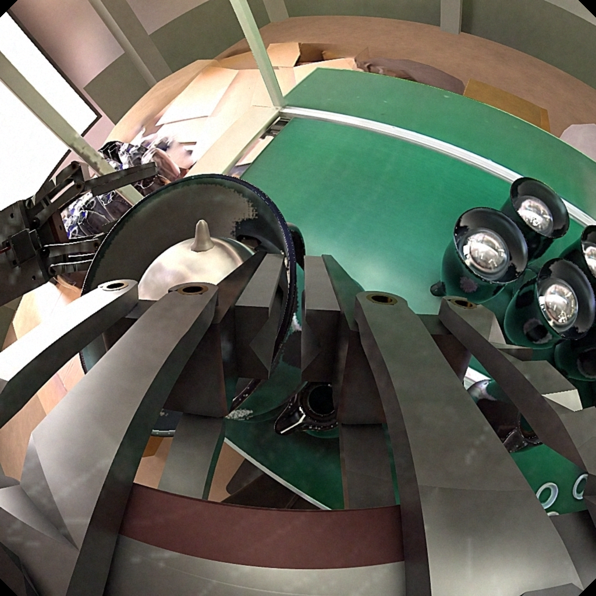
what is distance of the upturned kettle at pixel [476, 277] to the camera 34.7 centimeters
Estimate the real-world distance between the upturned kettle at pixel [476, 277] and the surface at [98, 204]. 149.4 centimeters
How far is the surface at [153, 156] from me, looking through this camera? 100.5 centimeters
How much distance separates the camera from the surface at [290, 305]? 9.9 centimeters
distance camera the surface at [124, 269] 15.4 centimeters
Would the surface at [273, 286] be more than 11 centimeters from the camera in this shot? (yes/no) no
